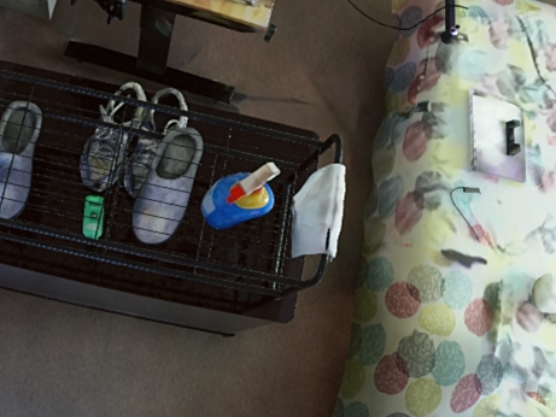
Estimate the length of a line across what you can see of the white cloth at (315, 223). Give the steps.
Physical size ≈ 16.1 cm
Endpoints: (313, 254), (321, 168)
Size in pixels = √((321 − 313)² + (254 − 168)²) = 86 px
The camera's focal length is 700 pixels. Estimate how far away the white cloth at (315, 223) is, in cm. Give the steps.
Distance from the camera = focal length × physical size / size in pixels = 700 × 16.1 / 86 = 131.0 cm
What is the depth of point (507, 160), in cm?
212.9
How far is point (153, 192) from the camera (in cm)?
141.1
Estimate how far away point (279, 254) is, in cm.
161.2
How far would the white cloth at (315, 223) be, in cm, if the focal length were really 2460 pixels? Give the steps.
Distance from the camera = focal length × physical size / size in pixels = 2460 × 16.1 / 86 = 460.5 cm
